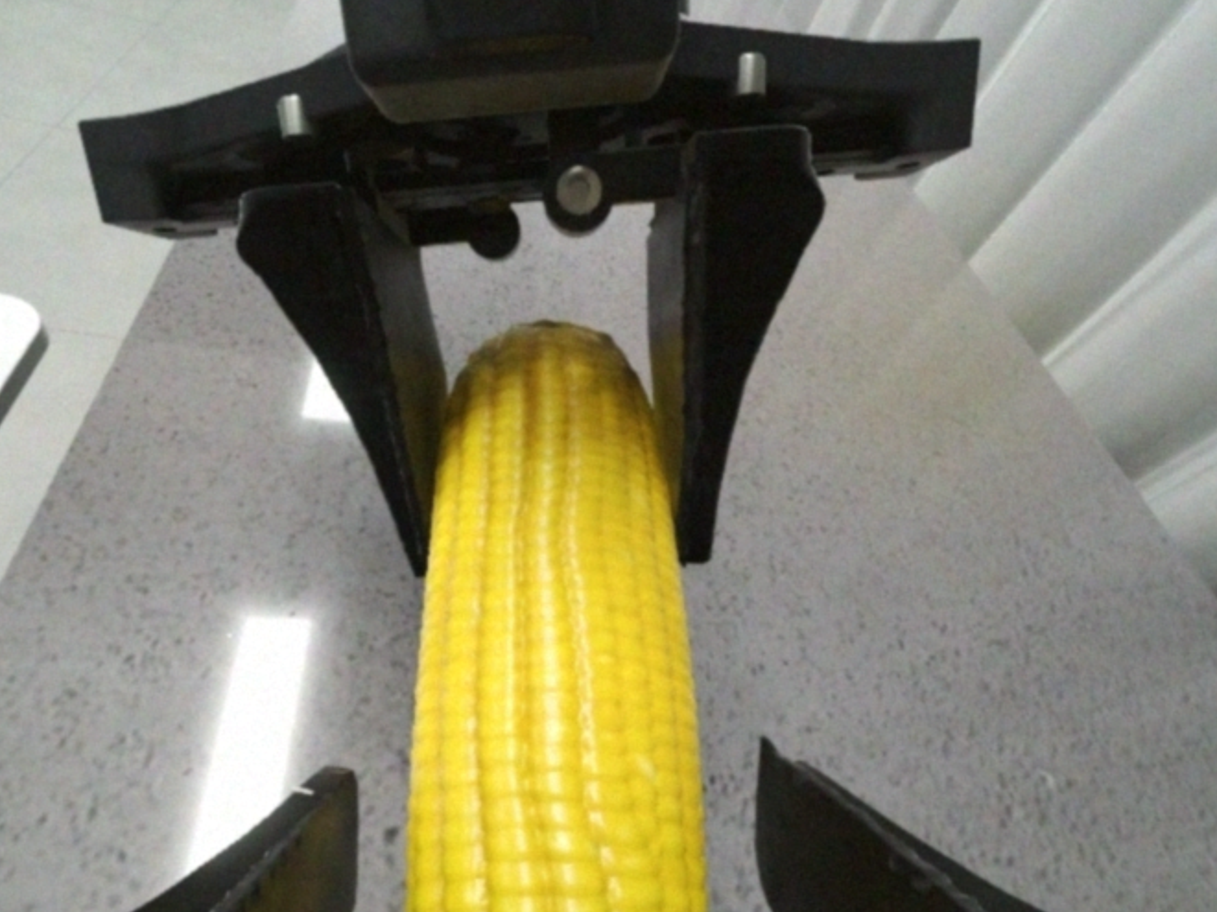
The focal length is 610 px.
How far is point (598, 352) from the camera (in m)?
0.120
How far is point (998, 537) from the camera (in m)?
0.331
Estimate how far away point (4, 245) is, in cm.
142.0
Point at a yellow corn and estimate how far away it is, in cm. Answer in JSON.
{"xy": [502, 820], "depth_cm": 7.2}
